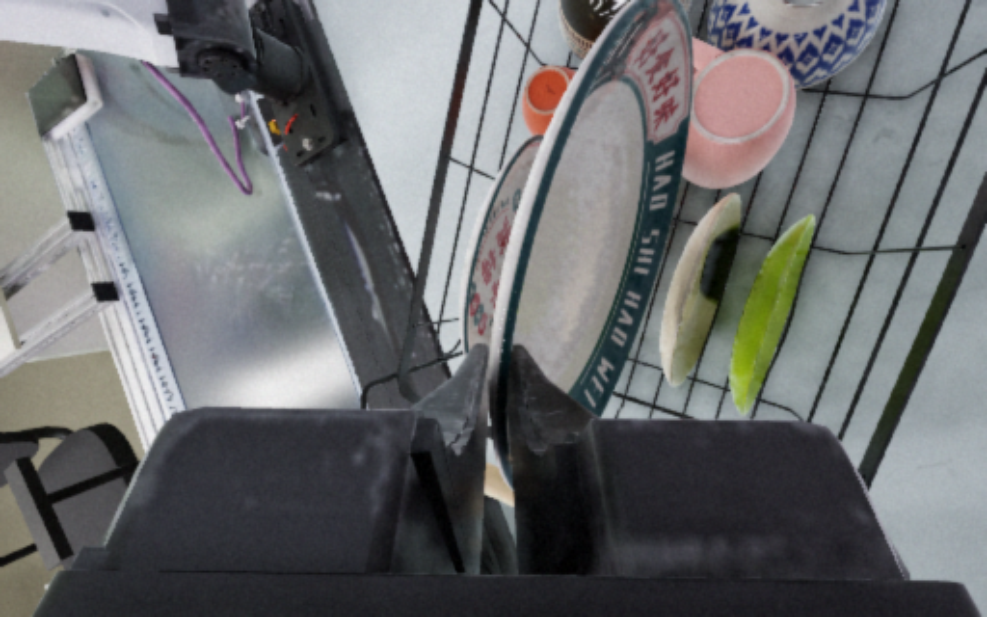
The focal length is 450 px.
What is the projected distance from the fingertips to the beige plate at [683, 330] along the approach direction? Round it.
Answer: Looks like 15 cm.
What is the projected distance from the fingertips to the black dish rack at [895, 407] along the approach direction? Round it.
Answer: Looks like 3 cm.
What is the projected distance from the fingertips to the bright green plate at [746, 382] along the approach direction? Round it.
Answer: Looks like 6 cm.
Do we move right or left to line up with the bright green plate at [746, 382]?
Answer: Right, no doubt.
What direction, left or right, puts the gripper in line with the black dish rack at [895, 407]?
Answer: Right, as far as I can tell.
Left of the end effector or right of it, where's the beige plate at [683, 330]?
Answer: I'm going with right.
